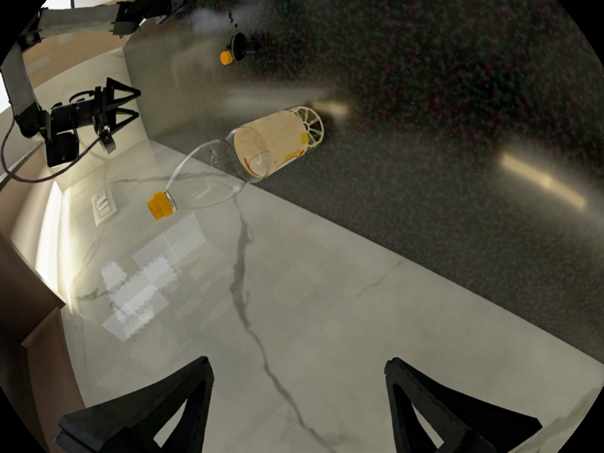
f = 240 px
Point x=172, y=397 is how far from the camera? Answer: I'd estimate 6.0 cm.
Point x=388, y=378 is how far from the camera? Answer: I'd estimate 9.6 cm.
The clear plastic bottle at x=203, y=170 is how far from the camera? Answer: I'd estimate 23.2 cm.
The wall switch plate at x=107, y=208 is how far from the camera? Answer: I'd estimate 57.9 cm.
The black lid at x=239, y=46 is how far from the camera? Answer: I'd estimate 30.7 cm.
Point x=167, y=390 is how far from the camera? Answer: I'd estimate 6.1 cm.
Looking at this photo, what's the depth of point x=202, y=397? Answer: Point x=202, y=397 sits about 8.4 cm away.
